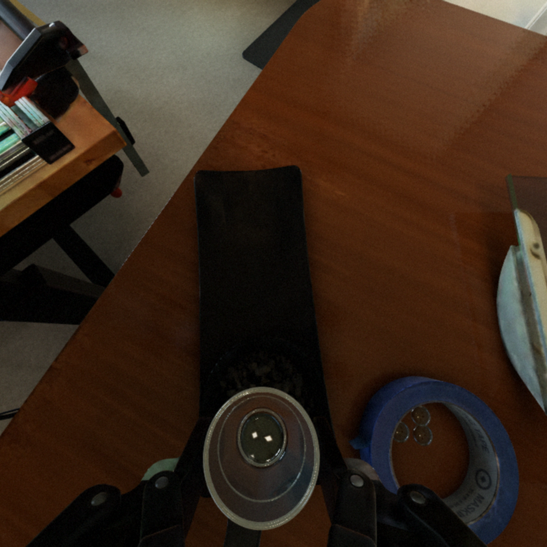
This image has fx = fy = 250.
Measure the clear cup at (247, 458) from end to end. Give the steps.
Physical size ≈ 5.1 cm
Edges: (202, 458), (319, 458)
Apparent size = 319 - 202 = 117 px
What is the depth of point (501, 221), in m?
0.259
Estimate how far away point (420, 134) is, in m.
0.286
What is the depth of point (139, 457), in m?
0.201
